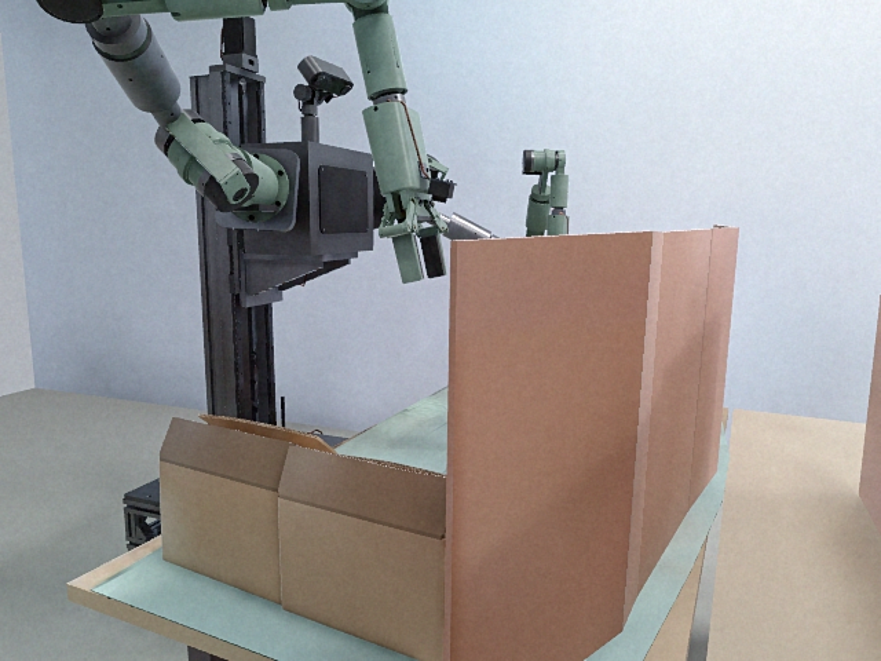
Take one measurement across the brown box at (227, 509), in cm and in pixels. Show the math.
Real span ≈ 19.5 cm
Edges: (203, 575), (259, 422)
Apparent span = √((259 − 203)² + (575 − 422)²) = 163 px
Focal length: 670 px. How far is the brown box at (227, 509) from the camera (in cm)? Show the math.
Distance = focal length × real span ÷ apparent span = 670 × 19.5 ÷ 163 = 80.2 cm
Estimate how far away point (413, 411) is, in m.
1.533
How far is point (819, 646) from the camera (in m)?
0.689
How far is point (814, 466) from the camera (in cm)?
119.9
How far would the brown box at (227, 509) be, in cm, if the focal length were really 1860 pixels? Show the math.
Distance = focal length × real span ÷ apparent span = 1860 × 19.5 ÷ 163 = 222.5 cm
